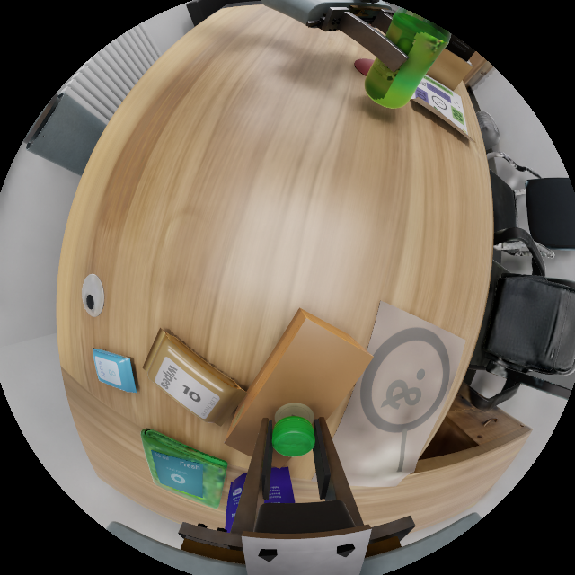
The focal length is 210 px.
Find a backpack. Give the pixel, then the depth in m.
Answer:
[512,328], 0.421 m

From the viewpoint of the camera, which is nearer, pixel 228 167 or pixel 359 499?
pixel 228 167

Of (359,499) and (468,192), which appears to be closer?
(468,192)

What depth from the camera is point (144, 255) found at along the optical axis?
0.732 ft

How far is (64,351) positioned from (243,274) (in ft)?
1.418

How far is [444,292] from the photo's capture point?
221 mm

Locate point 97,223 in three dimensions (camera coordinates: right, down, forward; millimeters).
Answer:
(-301, -102, 222)

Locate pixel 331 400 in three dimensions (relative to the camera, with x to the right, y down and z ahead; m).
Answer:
(0.036, 0.091, 0.149)

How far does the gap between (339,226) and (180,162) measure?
224 mm

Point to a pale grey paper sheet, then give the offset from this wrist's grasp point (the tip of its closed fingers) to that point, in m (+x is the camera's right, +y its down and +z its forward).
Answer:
[375, 457], offset (0.134, 0.161, 0.104)

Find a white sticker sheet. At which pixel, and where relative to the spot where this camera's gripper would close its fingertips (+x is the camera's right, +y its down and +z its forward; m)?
[441, 110], offset (0.279, -0.431, 0.082)

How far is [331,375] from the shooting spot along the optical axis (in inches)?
5.84

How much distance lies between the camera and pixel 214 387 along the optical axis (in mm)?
197

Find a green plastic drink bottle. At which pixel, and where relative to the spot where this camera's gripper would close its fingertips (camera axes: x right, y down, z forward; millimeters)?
(393, 92), offset (124, -342, 25)

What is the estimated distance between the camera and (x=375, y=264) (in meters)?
0.221

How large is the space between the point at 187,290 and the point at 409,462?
437mm

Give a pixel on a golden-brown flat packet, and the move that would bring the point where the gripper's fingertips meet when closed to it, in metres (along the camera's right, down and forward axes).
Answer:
[166, 364], offset (-0.141, -0.017, 0.074)

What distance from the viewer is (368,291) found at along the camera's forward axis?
0.222 m

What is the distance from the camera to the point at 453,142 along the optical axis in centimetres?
21.1

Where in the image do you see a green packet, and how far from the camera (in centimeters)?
[213,485], 20.7 centimeters

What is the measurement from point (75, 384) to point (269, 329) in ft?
1.466

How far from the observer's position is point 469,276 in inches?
8.66
